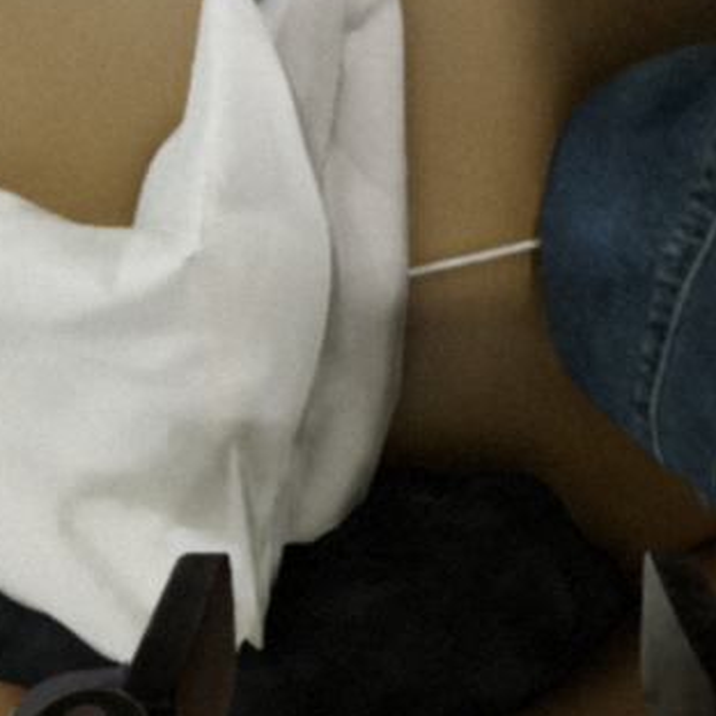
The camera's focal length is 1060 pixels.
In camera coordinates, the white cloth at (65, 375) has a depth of 37.7 cm.
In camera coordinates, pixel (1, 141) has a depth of 42.7 cm.
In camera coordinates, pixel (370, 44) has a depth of 38.8 cm.
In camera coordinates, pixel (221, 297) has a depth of 32.7 cm.
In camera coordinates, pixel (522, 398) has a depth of 49.1 cm.
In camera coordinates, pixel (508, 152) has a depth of 43.0 cm.
